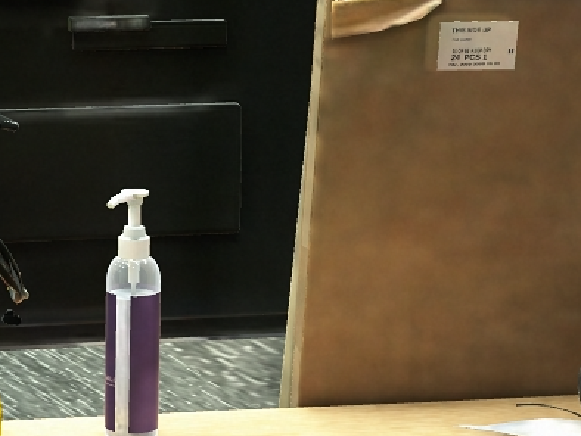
The purple pump bottle seen at (142,358): more than 1.5 m from the lens or not? Answer yes or no. -> Yes.
Tell me the distance from the viewpoint to the spot at (537,162). -> 2.98 m.
Camera distance of the spot at (419,12)? -> 2.90 m.
How much farther than the spot at (577,34) is the spot at (37,47) from the camera? -> 0.78 m.
Along the viewing direction, how far away is the spot at (189,430)? -> 2.92 m.
Estimate how far from the lens the spot at (244,196) is. -> 3.82 m.
